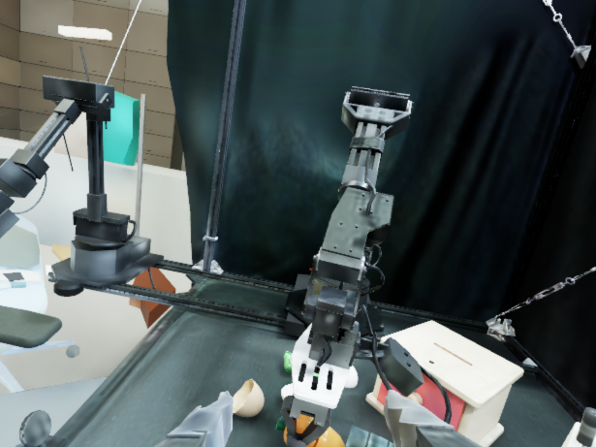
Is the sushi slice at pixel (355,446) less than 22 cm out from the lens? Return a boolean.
False
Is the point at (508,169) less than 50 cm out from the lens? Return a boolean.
False
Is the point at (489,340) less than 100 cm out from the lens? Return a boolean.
True
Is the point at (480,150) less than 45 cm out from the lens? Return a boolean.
False
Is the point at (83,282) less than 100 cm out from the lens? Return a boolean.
True
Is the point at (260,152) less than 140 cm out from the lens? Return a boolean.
True
